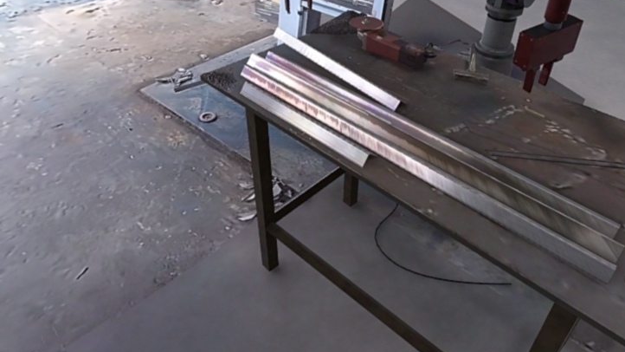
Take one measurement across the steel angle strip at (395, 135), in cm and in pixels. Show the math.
Real size ≈ 100.7 cm
Edge pixels: (250, 58), (619, 255)
Apparent size = √((619 - 250)² + (255 - 58)²) = 418 px
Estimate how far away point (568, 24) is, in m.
1.050
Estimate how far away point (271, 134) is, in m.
2.371
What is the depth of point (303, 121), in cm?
109.1
